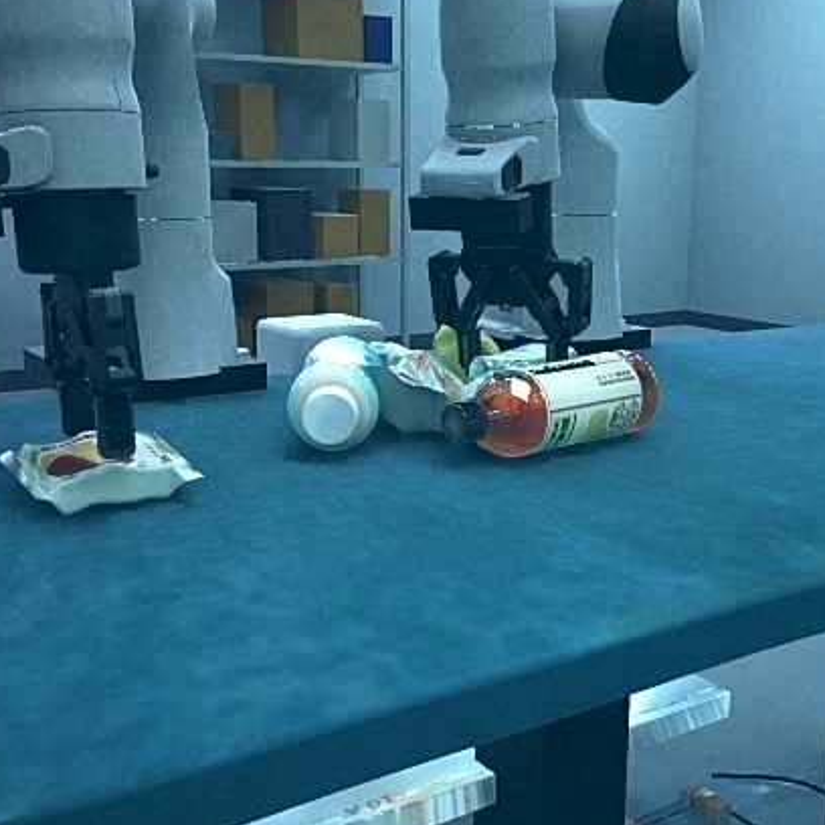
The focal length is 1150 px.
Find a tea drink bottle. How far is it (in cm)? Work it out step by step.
Location: (512, 395)
Endpoints: (556, 362), (571, 444)
Size in pixels = √((571 − 556)² + (444 − 362)²) = 83 px
Real size ≈ 6.4 cm
Distance = focal length × real size / size in pixels = 1150 × 6.4 / 83 = 88.7 cm
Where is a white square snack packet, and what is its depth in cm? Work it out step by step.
Location: (158, 474)
Endpoints: (22, 483), (177, 454)
Size in pixels = √((177 − 22)² + (483 − 454)²) = 158 px
Real size ≈ 10.8 cm
Distance = focal length × real size / size in pixels = 1150 × 10.8 / 158 = 78.6 cm
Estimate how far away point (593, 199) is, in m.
1.290
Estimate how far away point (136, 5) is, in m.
0.910
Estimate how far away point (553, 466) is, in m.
0.840
